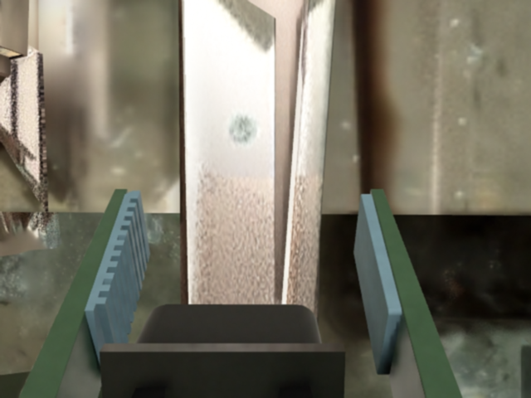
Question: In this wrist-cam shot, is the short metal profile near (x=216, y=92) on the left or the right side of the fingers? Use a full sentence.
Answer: The side of the gripper that the short metal profile near (x=216, y=92) is on is the left.

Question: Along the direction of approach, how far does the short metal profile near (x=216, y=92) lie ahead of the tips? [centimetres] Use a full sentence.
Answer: Only counting the approach direction, the short metal profile near (x=216, y=92) is forward of the fingertip plane by 3.4 cm.

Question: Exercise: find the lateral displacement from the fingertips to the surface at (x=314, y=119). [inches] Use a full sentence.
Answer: Measured sideways from the fingers, the position of the surface at (x=314, y=119) is 0.8 in right.

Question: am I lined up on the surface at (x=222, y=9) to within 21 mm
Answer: no

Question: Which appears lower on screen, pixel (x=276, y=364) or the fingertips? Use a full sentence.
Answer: In the shot, pixel (x=276, y=364) appears lower than the fingertips.

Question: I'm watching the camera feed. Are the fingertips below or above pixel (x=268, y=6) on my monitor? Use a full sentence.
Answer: The fingertips appear below pixel (x=268, y=6) in the image.

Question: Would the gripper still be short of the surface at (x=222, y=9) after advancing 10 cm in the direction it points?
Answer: no

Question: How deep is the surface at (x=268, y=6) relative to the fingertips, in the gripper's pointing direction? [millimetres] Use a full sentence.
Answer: The fingertips would come level with the surface at (x=268, y=6) after a forward move of 73 mm.

